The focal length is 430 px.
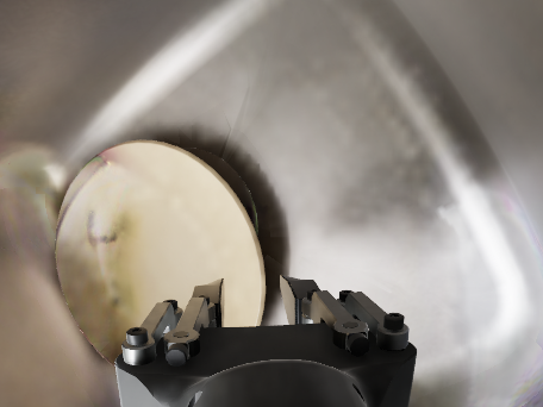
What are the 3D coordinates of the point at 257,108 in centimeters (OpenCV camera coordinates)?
(-0.8, -6.1, 27.7)

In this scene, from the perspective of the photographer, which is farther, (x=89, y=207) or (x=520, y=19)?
(x=89, y=207)

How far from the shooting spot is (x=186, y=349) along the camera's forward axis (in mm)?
118

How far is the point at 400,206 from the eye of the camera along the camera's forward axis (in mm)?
251

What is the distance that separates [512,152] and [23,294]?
337 mm

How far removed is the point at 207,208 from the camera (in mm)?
285

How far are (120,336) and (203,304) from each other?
206mm

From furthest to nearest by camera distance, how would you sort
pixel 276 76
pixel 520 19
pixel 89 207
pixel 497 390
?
pixel 89 207
pixel 276 76
pixel 497 390
pixel 520 19

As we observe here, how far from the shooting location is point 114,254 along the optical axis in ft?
1.065

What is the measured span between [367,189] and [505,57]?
6.04 inches

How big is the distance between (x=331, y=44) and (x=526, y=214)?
0.148 meters

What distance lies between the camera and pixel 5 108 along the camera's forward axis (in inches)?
9.48

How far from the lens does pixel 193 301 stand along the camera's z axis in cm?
15.4

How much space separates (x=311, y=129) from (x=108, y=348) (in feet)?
0.754

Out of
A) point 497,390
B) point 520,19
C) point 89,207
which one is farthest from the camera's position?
point 89,207

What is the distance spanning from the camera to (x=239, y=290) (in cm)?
27.8

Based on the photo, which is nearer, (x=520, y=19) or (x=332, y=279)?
(x=520, y=19)

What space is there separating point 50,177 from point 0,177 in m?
0.047

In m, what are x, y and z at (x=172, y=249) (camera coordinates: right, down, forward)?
(-0.071, 0.033, 0.304)

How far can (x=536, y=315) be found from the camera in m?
0.215

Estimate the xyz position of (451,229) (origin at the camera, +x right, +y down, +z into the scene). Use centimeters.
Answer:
(10.6, 1.4, 24.1)

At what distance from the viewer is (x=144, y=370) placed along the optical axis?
0.367 ft

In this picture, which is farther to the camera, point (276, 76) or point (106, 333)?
point (106, 333)
